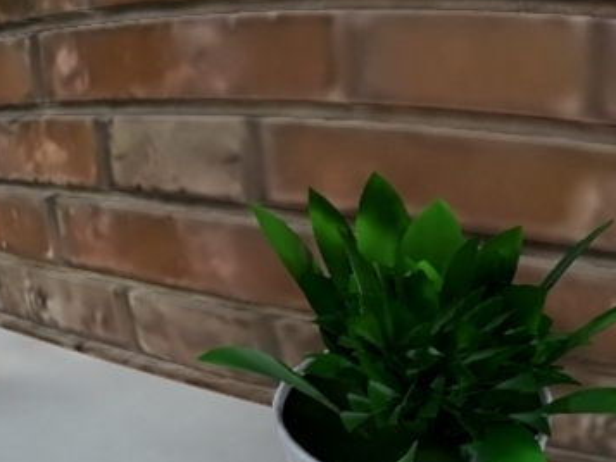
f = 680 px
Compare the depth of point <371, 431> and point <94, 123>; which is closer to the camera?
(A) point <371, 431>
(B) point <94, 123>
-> A
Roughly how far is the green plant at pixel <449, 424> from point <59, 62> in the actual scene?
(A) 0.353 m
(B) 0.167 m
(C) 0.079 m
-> A
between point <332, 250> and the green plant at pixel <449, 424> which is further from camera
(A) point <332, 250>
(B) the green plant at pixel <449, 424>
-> A
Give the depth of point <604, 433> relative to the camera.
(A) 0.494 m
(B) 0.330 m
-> B
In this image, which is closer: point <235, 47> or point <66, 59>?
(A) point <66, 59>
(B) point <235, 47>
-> B
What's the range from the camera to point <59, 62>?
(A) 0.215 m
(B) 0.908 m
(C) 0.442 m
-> C
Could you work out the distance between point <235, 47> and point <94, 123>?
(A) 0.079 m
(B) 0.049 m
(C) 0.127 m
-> C
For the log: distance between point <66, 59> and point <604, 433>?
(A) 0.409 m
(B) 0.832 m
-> A
